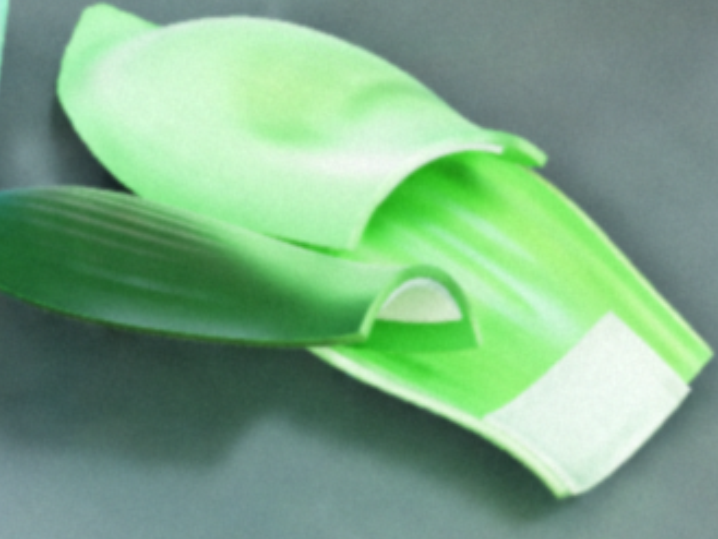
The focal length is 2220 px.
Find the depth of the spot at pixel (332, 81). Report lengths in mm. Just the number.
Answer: 221
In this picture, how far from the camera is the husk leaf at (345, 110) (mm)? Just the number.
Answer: 217
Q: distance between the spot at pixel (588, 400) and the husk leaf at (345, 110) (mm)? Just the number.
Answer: 37
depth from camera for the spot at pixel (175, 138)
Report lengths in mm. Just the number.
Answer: 223
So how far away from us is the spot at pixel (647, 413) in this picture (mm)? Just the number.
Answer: 219
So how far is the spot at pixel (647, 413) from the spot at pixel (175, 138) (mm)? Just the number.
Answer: 54
